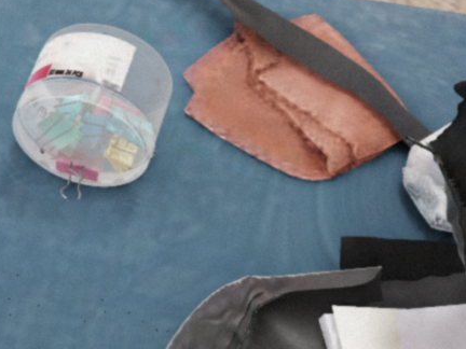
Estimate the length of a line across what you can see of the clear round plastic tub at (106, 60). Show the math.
True size ≈ 9.7 cm
Edges: (42, 48), (170, 97)
Size in pixels = √((170 - 42)² + (97 - 48)²) = 137 px
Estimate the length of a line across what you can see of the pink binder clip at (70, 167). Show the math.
True size ≈ 3.2 cm
Edges: (56, 163), (97, 176)
Size in pixels = √((97 - 56)² + (176 - 163)²) = 43 px
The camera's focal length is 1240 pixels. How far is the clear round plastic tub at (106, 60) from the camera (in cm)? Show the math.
Distance from the camera = focal length × true size / size in pixels = 1240 × 9.7 / 137 = 87.8 cm
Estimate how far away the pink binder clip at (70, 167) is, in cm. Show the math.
Distance from the camera = focal length × true size / size in pixels = 1240 × 3.2 / 43 = 92.3 cm
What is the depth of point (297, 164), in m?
0.927
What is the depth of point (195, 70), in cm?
97.8
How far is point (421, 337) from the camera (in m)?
0.831
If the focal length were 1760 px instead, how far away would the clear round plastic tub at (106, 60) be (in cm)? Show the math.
Distance from the camera = focal length × true size / size in pixels = 1760 × 9.7 / 137 = 124.6 cm
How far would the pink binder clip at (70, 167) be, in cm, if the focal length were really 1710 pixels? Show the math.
Distance from the camera = focal length × true size / size in pixels = 1710 × 3.2 / 43 = 127.3 cm
